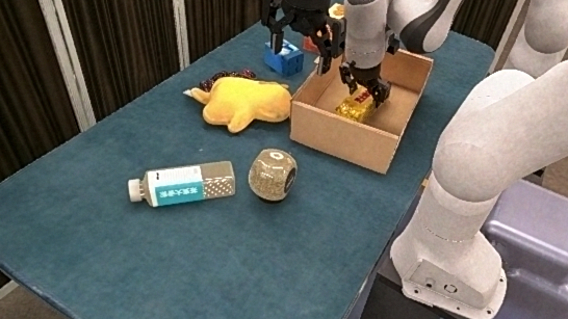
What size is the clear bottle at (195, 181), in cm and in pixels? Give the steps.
Actual size: about 18.1 cm
Edge pixels: (139, 190), (234, 176)
Apparent size = sqrt((234 - 139)^2 + (190 - 176)^2) = 96 px
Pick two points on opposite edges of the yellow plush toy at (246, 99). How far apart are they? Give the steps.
Actual size: about 20.2 cm
Edge pixels: (202, 111), (286, 90)
Apparent size = sqrt((286 - 202)^2 + (111 - 90)^2) = 87 px
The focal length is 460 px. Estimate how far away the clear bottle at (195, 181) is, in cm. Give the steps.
Distance = focal length * actual size / apparent size = 460 * 18.1 / 96 = 86.7 cm
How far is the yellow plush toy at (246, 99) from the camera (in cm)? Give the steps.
Distance = focal length * actual size / apparent size = 460 * 20.2 / 87 = 106.8 cm
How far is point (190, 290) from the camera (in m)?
0.797
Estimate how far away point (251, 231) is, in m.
0.901
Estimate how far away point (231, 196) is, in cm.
95.5
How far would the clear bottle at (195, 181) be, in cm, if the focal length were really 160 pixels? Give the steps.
Distance = focal length * actual size / apparent size = 160 * 18.1 / 96 = 30.2 cm
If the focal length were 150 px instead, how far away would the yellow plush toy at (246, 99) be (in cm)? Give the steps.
Distance = focal length * actual size / apparent size = 150 * 20.2 / 87 = 34.8 cm
